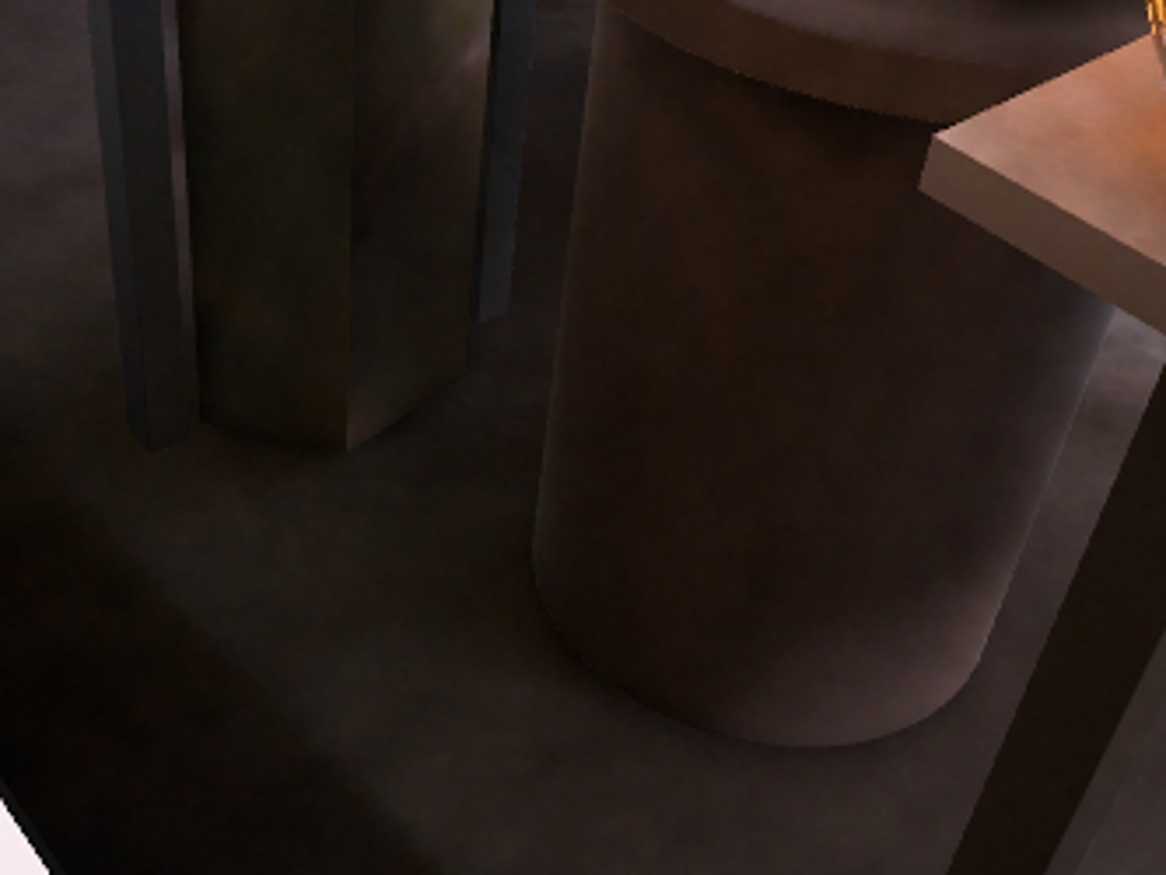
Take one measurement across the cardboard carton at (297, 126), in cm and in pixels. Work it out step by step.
Physical size ≈ 19.8 cm
Edge pixels: (182, 118), (482, 141)
Size in the image = √((482 − 182)² + (141 − 118)²) = 301 px
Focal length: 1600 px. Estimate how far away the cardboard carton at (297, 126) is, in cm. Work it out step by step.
Depth = focal length × physical size / size in the image = 1600 × 19.8 / 301 = 105.2 cm
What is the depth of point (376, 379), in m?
1.098
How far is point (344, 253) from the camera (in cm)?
100.7
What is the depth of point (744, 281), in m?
0.755
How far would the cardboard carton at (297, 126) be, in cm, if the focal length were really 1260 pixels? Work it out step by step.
Depth = focal length × physical size / size in the image = 1260 × 19.8 / 301 = 82.9 cm
